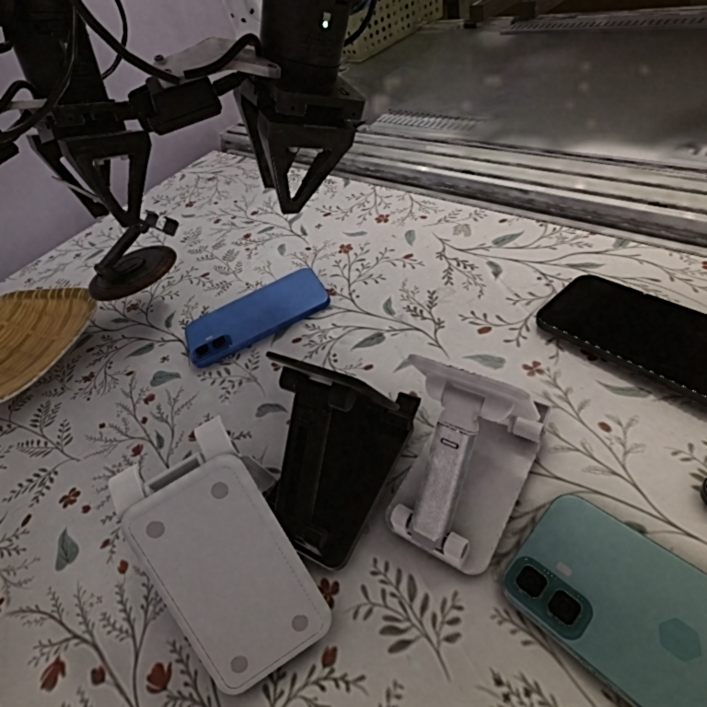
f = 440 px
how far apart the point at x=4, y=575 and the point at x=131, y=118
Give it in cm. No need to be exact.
approx. 37 centimeters
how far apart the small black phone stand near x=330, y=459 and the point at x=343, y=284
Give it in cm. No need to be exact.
approx. 20 centimeters
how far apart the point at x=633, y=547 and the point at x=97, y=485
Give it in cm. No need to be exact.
approx. 38 centimeters
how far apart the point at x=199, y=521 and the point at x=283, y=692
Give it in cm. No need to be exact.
approx. 10 centimeters
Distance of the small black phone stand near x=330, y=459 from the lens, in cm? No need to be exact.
approx. 31 centimeters
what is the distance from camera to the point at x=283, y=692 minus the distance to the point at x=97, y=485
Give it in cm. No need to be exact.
approx. -12 centimeters
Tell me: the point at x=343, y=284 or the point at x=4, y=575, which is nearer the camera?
the point at x=4, y=575
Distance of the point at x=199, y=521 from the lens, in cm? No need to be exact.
approx. 22 centimeters
